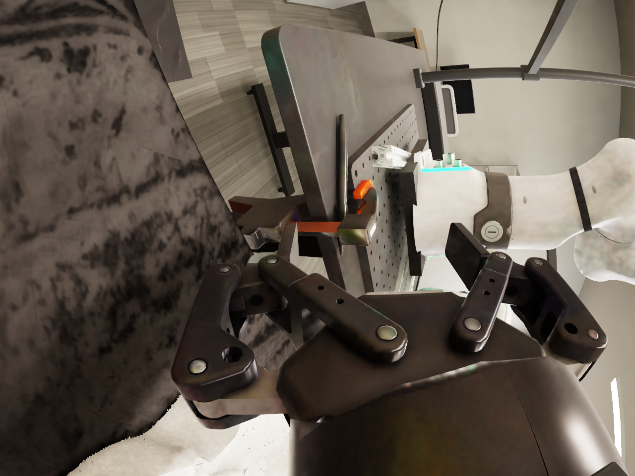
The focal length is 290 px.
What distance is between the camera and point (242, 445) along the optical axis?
0.156 m

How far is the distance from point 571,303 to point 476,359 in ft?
0.175

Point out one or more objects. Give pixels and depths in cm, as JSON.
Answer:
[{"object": "dark grey rod", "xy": [342, 189], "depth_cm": 28.2}]

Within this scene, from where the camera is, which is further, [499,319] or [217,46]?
[217,46]

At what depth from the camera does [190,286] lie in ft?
0.544

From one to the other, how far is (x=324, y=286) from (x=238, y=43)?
165.6 centimetres

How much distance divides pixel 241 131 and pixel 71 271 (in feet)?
4.681

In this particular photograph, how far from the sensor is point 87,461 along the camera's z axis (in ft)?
0.282

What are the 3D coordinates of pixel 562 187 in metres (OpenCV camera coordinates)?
(0.331, -0.068, 0.296)

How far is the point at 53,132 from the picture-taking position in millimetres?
88

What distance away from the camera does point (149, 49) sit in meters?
0.124

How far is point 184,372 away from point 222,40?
159.3cm

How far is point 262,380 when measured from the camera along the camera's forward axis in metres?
0.074

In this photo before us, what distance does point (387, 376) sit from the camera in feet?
0.221

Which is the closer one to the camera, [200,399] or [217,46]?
[200,399]

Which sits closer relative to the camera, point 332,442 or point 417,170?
point 332,442

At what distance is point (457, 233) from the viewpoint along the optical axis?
5.72 inches

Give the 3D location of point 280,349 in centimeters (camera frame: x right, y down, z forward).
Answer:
(-3.3, 10.0, 24.9)
